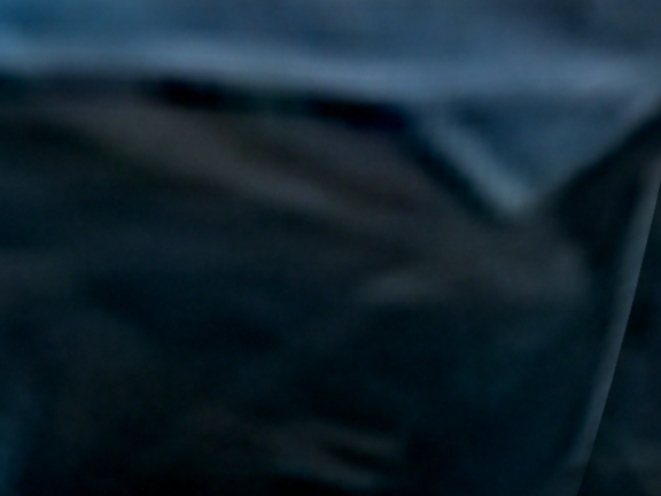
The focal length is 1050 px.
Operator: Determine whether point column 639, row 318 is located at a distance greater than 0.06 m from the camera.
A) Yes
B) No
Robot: A
